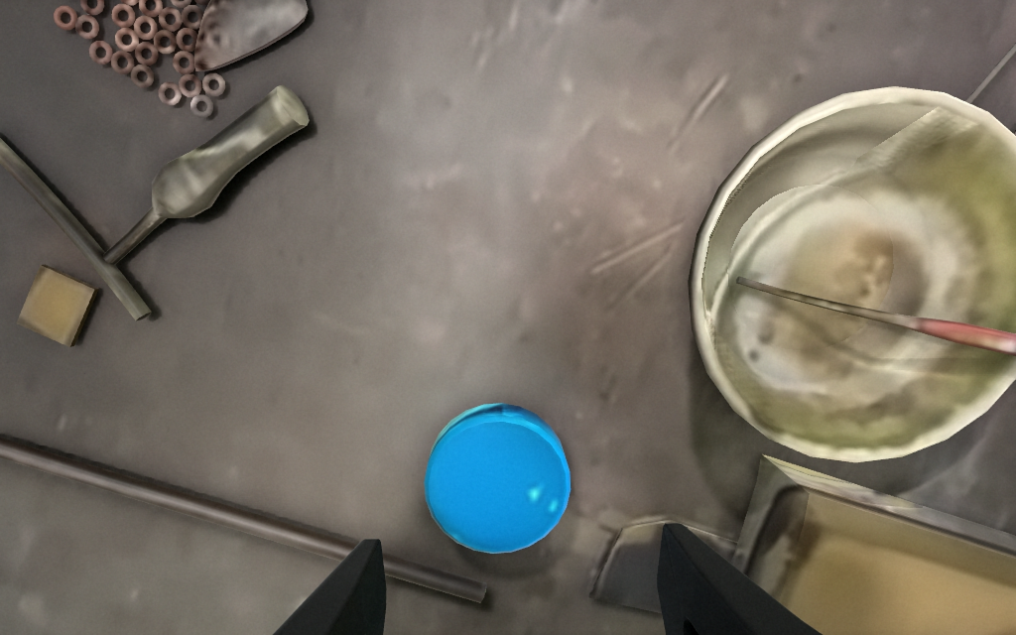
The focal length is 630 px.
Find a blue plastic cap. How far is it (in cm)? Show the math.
Location: (469, 493)
Opposite edges: (472, 408), (519, 549)
Size in the image = √((519 - 472)² + (549 - 408)²) = 149 px
Real size ≈ 3.2 cm
Depth = focal length × real size / size in the image = 630 × 3.2 / 149 = 13.5 cm
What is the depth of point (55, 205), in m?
0.13
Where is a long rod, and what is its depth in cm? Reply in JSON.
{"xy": [259, 526], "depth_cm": 14.2}
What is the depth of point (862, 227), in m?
0.14
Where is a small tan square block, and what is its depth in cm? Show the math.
Location: (56, 307)
Opposite edges: (44, 336), (70, 275)
Size in the image = √((70 - 44)² + (336 - 275)²) = 66 px
Real size ≈ 1.5 cm
Depth = focal length × real size / size in the image = 630 × 1.5 / 66 = 14.3 cm
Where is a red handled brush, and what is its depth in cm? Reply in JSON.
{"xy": [954, 327], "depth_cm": 11.8}
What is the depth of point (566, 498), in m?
0.14
